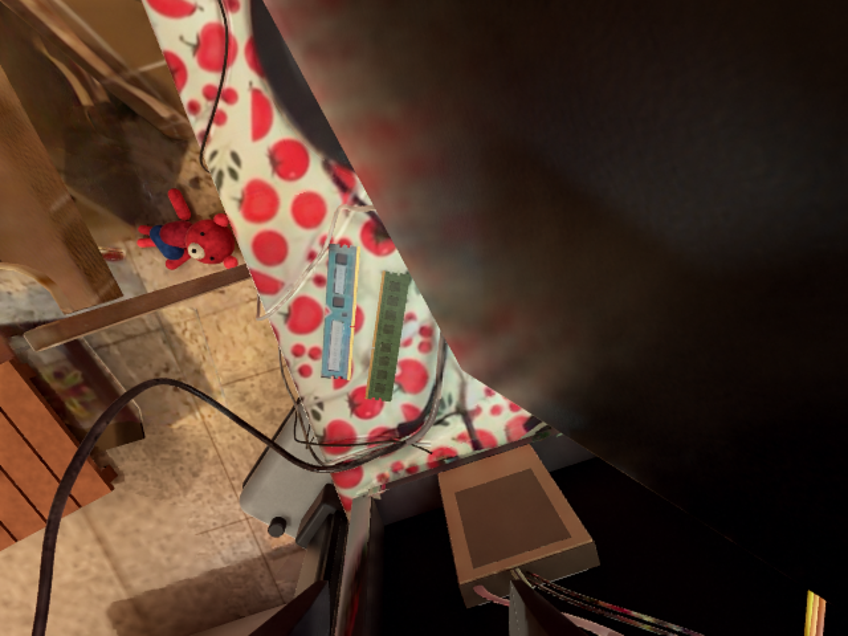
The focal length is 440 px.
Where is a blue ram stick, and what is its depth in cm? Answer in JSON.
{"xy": [341, 329], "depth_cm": 43.0}
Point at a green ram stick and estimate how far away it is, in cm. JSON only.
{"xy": [383, 362], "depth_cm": 44.0}
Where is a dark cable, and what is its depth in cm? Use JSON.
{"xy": [47, 573], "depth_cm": 31.0}
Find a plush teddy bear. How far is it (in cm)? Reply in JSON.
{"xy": [206, 236], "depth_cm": 102.2}
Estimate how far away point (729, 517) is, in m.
0.082
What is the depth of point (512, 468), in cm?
42.5
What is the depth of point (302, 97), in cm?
38.2
